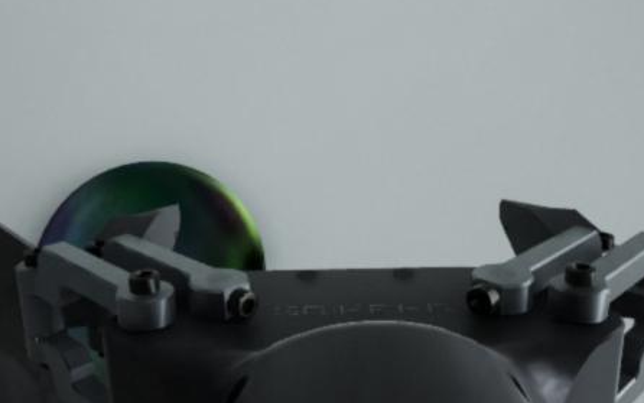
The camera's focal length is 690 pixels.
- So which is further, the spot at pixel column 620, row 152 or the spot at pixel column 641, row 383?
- The spot at pixel column 620, row 152.
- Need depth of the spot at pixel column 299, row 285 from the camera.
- About 13.9 centimetres.
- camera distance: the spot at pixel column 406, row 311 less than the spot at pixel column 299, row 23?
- Yes.
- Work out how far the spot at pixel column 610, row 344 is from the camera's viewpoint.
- About 11.8 centimetres.
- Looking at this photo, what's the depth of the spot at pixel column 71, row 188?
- About 31.4 centimetres.
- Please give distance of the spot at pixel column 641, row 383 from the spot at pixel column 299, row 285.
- About 7.9 centimetres.
